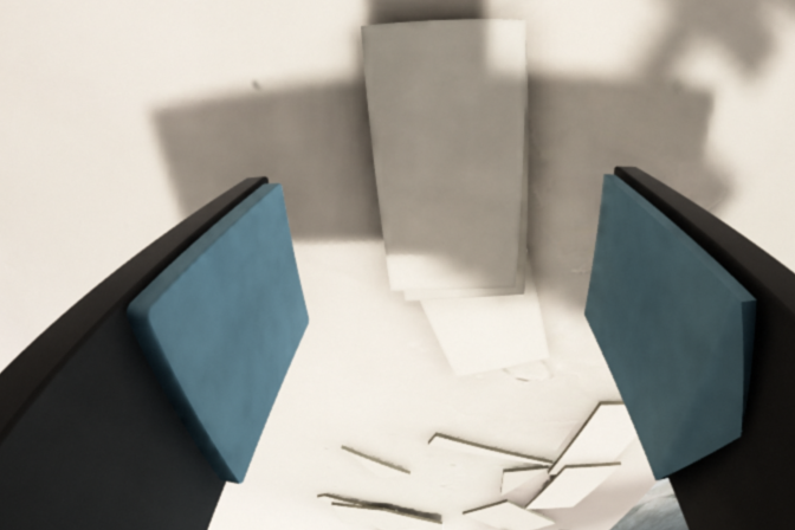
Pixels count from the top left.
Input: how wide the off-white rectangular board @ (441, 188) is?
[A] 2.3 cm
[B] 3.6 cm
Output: [B] 3.6 cm
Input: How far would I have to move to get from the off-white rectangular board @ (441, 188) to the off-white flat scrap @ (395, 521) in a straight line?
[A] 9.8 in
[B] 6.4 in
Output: [A] 9.8 in
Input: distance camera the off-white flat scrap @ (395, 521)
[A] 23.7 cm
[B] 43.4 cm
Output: [A] 23.7 cm
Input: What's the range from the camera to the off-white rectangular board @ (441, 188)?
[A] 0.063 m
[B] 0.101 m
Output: [B] 0.101 m
